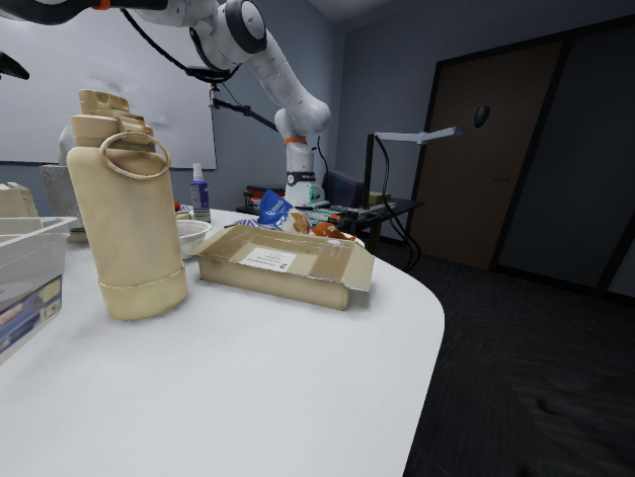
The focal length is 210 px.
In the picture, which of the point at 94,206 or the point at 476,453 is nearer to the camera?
the point at 94,206

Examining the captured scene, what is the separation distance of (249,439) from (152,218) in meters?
0.25

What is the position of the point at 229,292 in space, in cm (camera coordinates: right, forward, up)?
(-14.4, 34.5, -8.9)

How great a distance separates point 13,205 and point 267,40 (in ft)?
2.22

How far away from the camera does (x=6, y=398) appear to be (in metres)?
0.18

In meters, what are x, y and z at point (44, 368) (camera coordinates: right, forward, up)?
(-0.264, 0.203, -0.126)

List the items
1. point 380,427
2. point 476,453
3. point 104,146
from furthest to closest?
point 476,453, point 104,146, point 380,427

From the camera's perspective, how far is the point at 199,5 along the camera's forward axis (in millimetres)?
472

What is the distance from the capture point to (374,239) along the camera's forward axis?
1691 mm

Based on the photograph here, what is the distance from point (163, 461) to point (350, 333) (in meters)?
0.20

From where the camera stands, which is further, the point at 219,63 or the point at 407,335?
the point at 219,63

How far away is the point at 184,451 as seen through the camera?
0.15 meters

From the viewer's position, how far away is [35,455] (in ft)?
0.47

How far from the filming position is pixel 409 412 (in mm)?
186

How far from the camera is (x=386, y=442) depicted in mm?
164

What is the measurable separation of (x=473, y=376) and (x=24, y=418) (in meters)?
1.52

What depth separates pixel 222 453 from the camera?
15.1 centimetres
